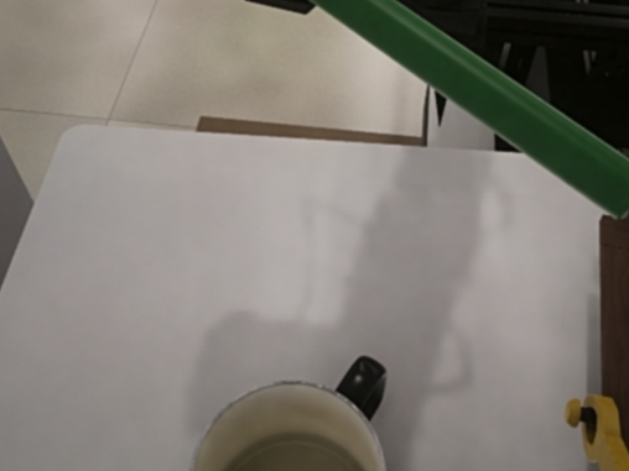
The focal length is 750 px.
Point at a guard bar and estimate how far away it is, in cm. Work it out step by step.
Location: (542, 132)
Edge pixels: (434, 88), (463, 47)
Apparent size = sqrt((463 - 434)^2 + (88 - 47)^2) = 50 px
Physical size ≈ 1.2 cm
Distance = focal length * physical size / apparent size = 750 * 1.2 / 50 = 18.0 cm
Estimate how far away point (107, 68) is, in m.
1.562
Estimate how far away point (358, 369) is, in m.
0.354
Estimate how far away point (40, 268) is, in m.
0.468
